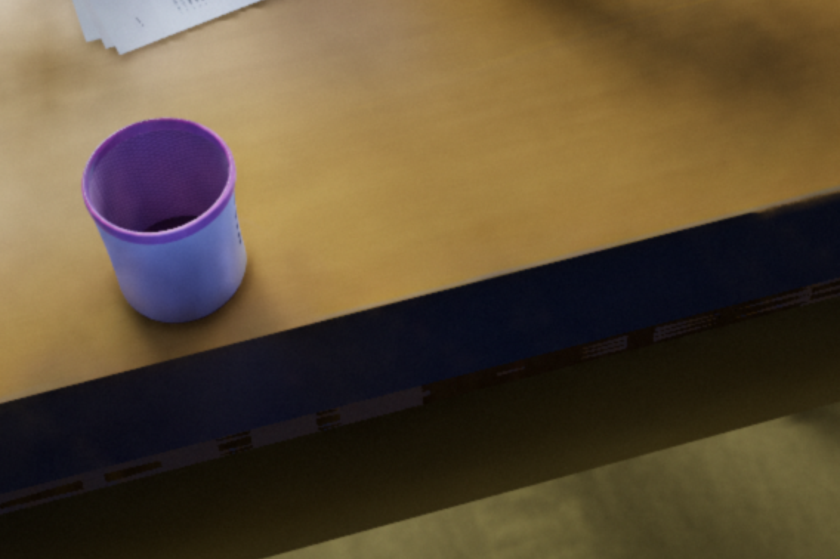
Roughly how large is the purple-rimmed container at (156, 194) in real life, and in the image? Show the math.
Real size: about 12.6 cm
Edge pixels: (134, 122), (214, 311)
Size in pixels = sqrt((214 - 134)^2 + (311 - 122)^2) = 205 px
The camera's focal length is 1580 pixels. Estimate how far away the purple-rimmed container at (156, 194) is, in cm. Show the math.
Depth = focal length * real size / size in pixels = 1580 * 12.6 / 205 = 97.1 cm
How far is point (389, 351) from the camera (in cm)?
95.5
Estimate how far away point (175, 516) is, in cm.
119.2
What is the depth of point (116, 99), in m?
1.08
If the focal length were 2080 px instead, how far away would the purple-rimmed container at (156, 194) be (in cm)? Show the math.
Depth = focal length * real size / size in pixels = 2080 * 12.6 / 205 = 127.8 cm
